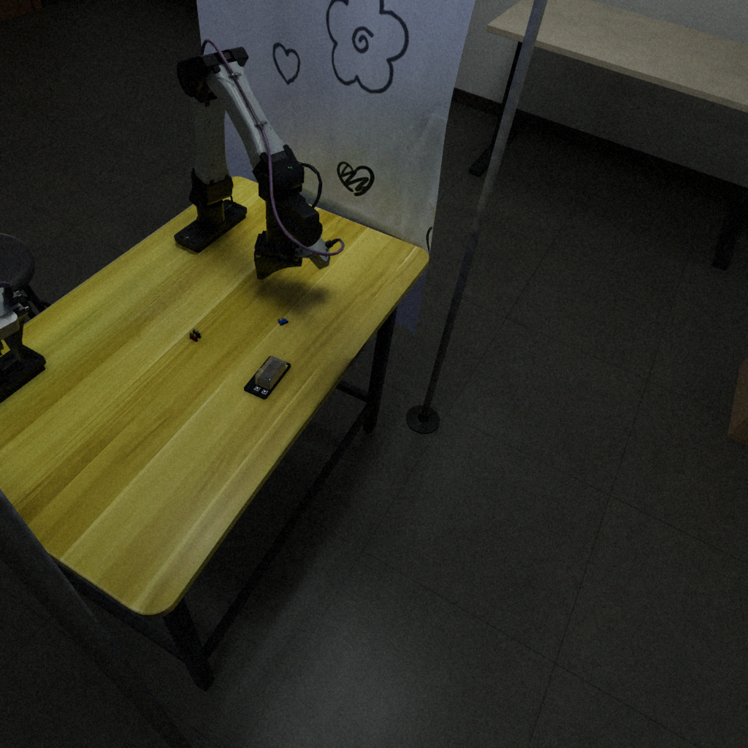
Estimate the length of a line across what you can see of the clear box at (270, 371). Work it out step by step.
Physical span ≈ 7.0 cm
Opposite edges: (260, 385), (281, 357)
Span in the image = √((281 - 260)² + (385 - 357)²) = 35 px
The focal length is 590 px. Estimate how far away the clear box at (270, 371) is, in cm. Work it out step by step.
Distance from the camera = focal length · physical span / span in the image = 590 · 7.0 / 35 = 118.0 cm
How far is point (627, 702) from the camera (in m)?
1.547
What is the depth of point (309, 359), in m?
1.220
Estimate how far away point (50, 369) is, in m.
1.134
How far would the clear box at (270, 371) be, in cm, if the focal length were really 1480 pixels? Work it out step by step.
Distance from the camera = focal length · physical span / span in the image = 1480 · 7.0 / 35 = 296.0 cm
